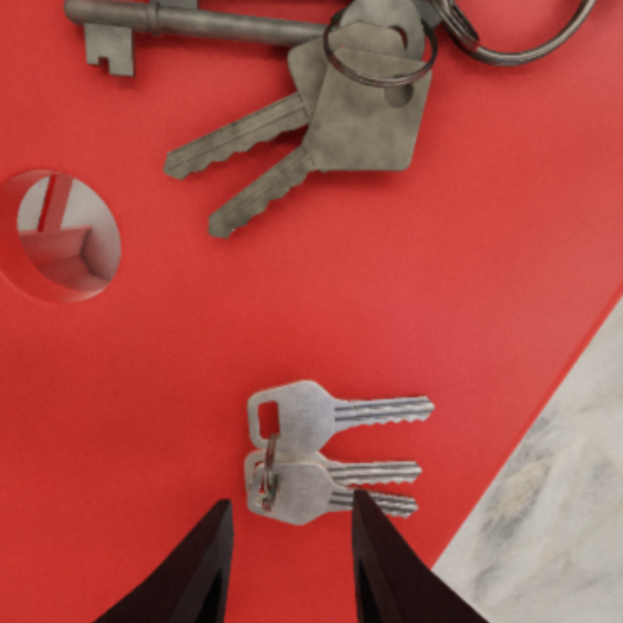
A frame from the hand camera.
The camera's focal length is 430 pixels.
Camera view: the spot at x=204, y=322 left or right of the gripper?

left

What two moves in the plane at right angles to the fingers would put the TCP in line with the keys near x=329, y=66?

0.8 cm right / 10.0 cm up

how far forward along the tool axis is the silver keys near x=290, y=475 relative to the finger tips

approximately 1.3 cm

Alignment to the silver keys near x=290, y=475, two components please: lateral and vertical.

0.1 cm left / 0.1 cm up

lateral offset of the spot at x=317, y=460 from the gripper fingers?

0.7 cm right

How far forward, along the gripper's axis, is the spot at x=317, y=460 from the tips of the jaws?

approximately 1.6 cm

